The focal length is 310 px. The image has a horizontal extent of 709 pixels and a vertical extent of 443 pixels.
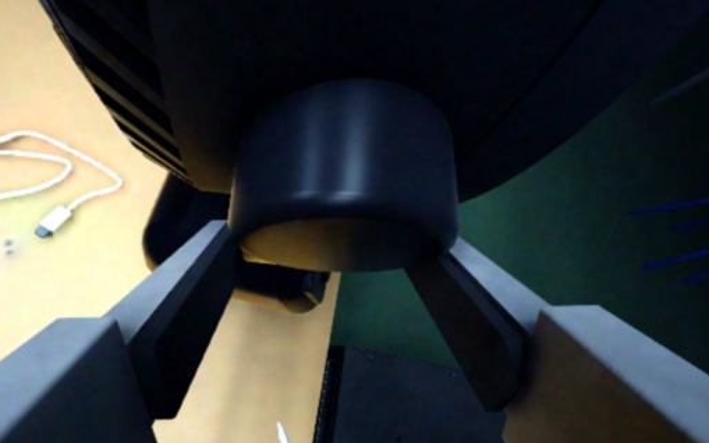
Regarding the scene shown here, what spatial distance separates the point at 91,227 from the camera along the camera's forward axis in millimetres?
208

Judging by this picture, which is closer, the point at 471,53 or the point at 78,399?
the point at 78,399

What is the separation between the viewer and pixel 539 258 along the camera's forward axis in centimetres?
153.1

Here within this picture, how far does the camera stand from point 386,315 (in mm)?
1109

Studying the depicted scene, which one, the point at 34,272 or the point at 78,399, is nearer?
the point at 78,399

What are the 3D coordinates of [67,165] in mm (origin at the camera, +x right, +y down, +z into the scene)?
(-218, -41, 214)

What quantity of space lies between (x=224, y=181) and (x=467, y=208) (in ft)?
4.88

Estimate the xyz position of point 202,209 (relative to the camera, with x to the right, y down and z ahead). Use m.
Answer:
(-0.081, -0.005, 0.156)

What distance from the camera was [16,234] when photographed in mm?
187

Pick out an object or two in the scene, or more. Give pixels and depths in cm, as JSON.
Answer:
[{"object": "white charging cable", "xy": [43, 230], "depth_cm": 19.2}]

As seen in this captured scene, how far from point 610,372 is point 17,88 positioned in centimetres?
36.5

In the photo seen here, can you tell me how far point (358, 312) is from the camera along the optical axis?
1070 mm

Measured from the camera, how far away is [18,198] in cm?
19.6

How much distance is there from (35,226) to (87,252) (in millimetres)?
38

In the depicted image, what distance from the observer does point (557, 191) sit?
5.812ft

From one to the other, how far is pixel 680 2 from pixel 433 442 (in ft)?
2.55

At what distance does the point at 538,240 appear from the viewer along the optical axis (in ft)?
5.16

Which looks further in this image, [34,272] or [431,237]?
[34,272]
